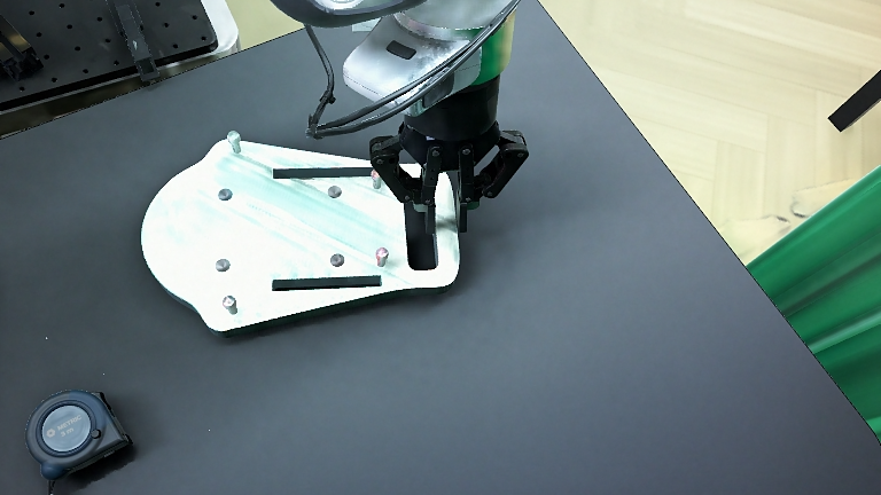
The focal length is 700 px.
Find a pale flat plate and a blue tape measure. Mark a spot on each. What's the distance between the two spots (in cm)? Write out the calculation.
Pale flat plate: pixel (196, 219), depth ≈ 62.9 cm
Blue tape measure: pixel (59, 438), depth ≈ 53.2 cm
Difference across the image ≈ 18.4 cm
Depth difference = 62.9 - 53.2 = 9.7 cm
Distance = √(difference across the image² + depth difference²) = √(18.4² + 9.7²) = 20.8 cm
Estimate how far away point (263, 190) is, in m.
0.648
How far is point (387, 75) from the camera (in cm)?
46.3
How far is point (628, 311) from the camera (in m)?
0.665
